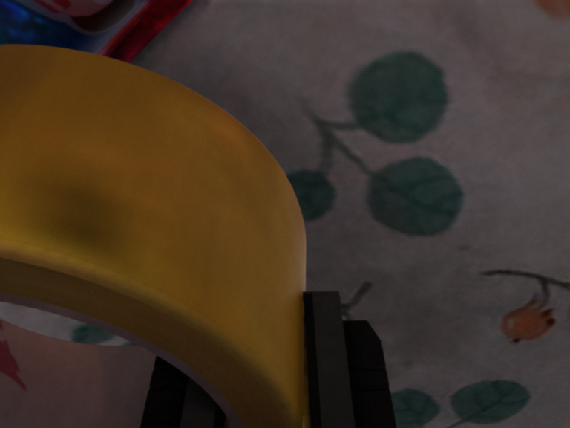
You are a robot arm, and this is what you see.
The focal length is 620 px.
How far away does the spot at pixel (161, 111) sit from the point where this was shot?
~10.4 cm
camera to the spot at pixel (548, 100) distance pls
~19.1 cm
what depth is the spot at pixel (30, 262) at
~7.2 cm
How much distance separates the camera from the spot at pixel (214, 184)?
~9.9 cm
